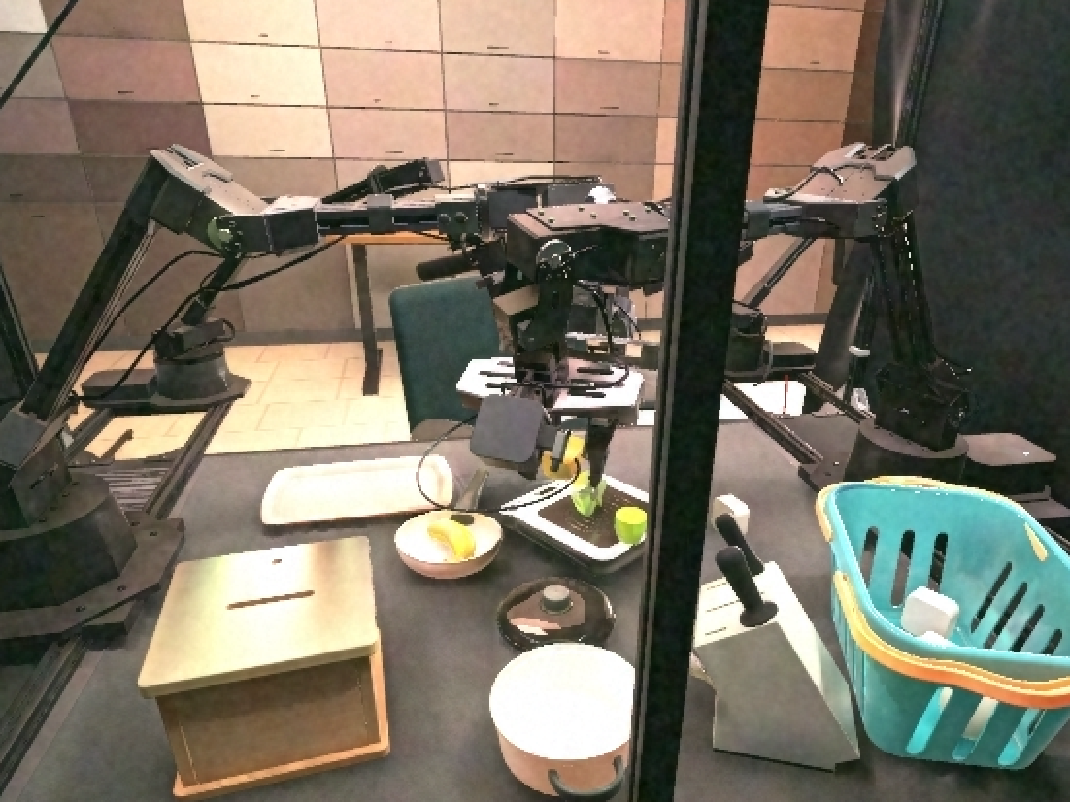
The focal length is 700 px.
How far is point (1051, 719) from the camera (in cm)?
49.2
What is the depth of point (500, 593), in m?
0.72
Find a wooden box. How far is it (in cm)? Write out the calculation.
Pixel: (286, 709)
Edge pixels: (243, 553), (277, 782)
Apparent span = sqrt((277 - 243)^2 + (782 - 553)^2) = 232 px
Real span: about 17.8 cm
Distance = focal length * real span / apparent span = 700 * 17.8 / 232 = 53.7 cm
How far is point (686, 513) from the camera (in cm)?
28.9
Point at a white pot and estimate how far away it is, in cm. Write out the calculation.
Pixel: (566, 723)
Edge pixels: (553, 795), (565, 638)
Apparent span = sqrt((565 - 553)^2 + (795 - 638)^2) = 157 px
Real span: about 12.0 cm
Distance = focal length * real span / apparent span = 700 * 12.0 / 157 = 53.5 cm
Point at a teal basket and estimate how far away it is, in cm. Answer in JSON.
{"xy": [880, 659], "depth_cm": 46.9}
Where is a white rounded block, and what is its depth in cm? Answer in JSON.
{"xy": [927, 618], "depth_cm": 65.5}
